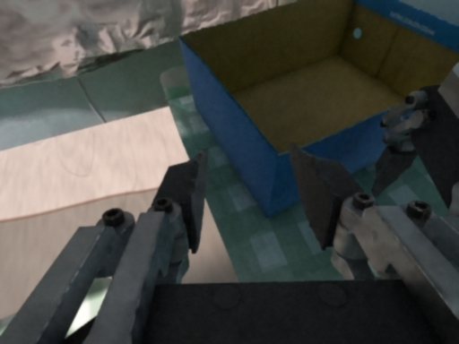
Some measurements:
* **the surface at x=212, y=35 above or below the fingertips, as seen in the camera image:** above
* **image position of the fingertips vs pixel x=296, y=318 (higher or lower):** higher
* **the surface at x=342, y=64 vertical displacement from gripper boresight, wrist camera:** up 0.2 in
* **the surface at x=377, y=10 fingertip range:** 16.3 in
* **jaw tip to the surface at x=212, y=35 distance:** 11.0 in
